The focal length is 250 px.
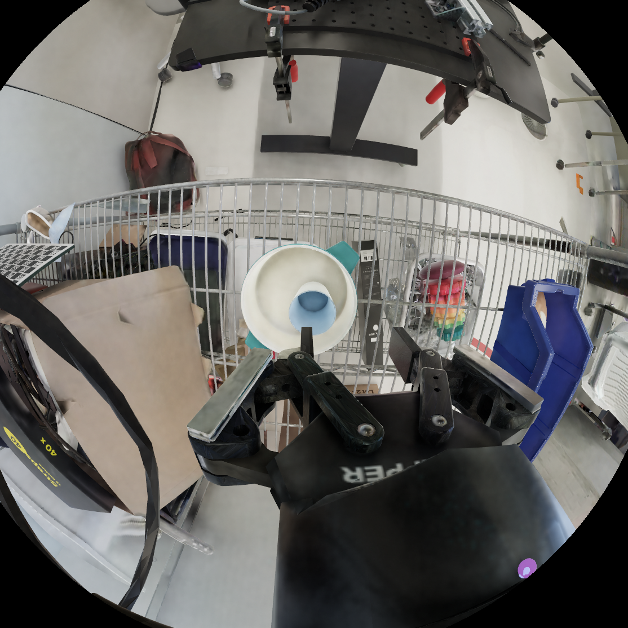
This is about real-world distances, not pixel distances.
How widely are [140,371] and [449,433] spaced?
12.50 inches

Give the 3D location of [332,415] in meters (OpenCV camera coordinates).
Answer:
(0.007, 0.034, 0.078)

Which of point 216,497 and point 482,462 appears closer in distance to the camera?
point 482,462

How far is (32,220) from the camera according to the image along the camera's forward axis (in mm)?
238

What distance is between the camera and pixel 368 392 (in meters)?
1.147

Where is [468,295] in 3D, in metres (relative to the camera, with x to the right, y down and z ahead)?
(0.537, -0.056, 0.752)

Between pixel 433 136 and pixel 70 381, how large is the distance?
1324mm

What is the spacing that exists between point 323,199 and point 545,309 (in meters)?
0.859

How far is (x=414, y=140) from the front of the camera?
0.826 metres

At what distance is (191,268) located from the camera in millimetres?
685

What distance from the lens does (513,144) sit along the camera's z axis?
780 mm

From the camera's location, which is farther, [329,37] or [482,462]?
[329,37]

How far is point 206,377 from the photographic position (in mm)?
363

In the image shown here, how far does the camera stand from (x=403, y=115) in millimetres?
787

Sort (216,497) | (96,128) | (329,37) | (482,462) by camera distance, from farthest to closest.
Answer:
1. (216,497)
2. (96,128)
3. (329,37)
4. (482,462)

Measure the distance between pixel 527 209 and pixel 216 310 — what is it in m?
1.529

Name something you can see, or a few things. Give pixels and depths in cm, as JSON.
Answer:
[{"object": "black box", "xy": [92, 488], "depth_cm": 18.2}]

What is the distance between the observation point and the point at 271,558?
2.016ft
